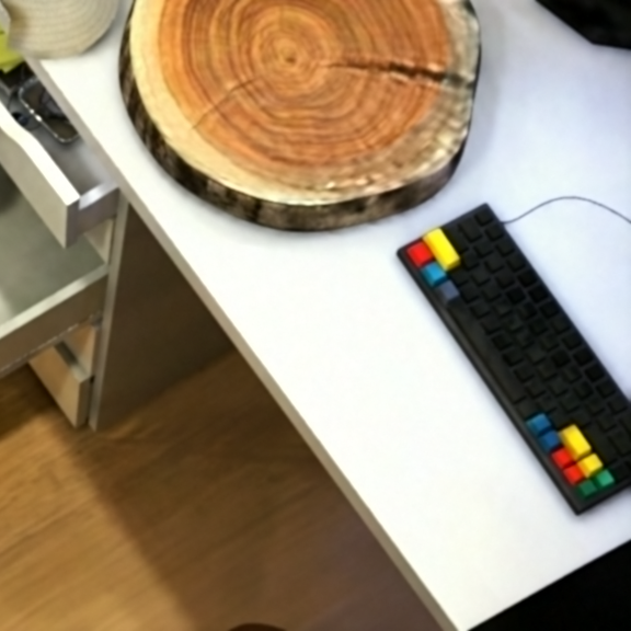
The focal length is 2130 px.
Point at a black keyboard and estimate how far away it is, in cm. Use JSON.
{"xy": [562, 429], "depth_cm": 197.1}
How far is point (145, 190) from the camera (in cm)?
207.2
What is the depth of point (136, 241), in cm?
226.6
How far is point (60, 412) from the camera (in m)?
2.765
